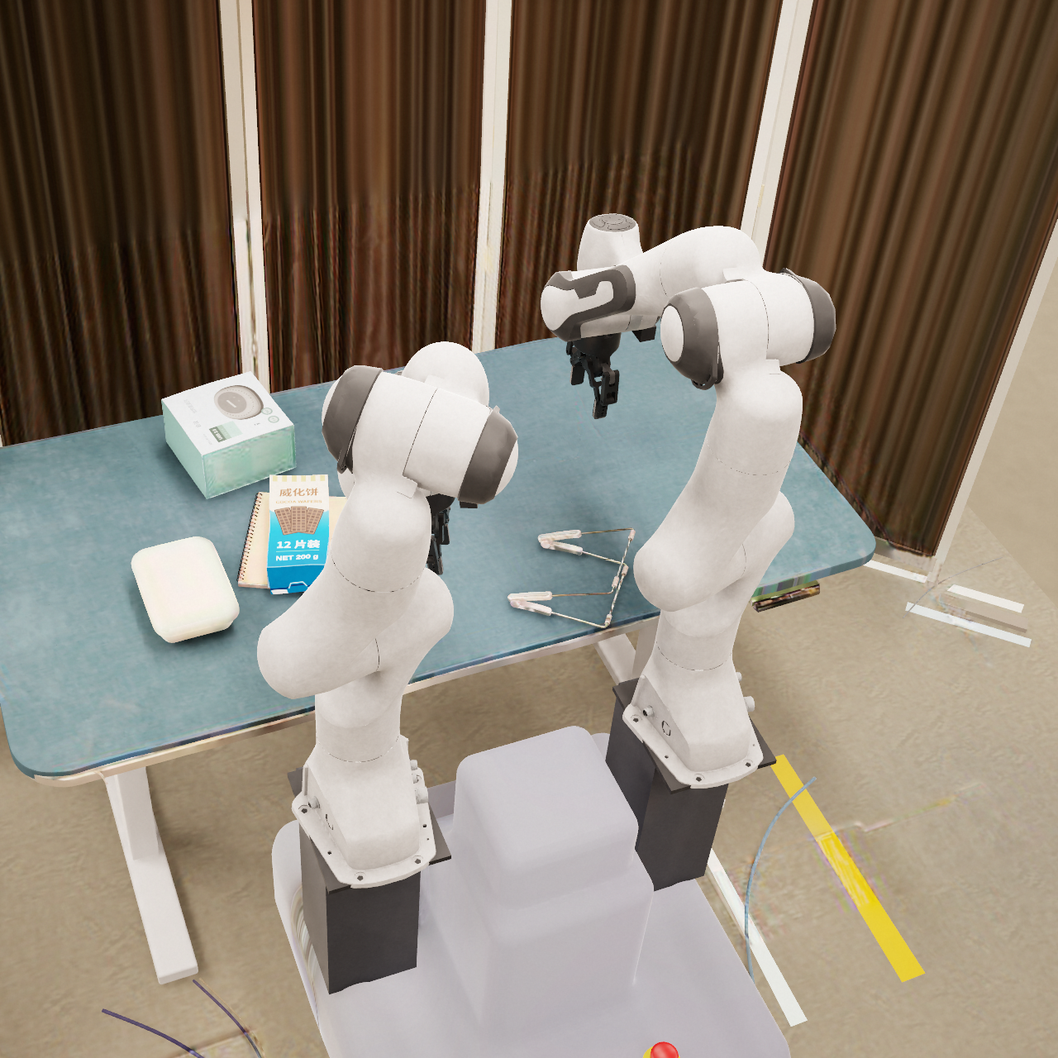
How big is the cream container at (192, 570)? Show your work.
Actual size: about 13.0 cm
Edges: (143, 603), (226, 574)
Size in pixels = sqrt((226 - 143)^2 + (603 - 574)^2) = 88 px
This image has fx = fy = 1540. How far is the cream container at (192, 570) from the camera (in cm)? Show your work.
Depth = focal length * actual size / size in pixels = 1540 * 13.0 / 88 = 227.5 cm
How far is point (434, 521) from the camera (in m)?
2.229
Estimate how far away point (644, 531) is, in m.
2.561
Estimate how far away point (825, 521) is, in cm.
261.0
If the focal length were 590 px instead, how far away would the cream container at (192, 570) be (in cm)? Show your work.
Depth = focal length * actual size / size in pixels = 590 * 13.0 / 88 = 87.2 cm
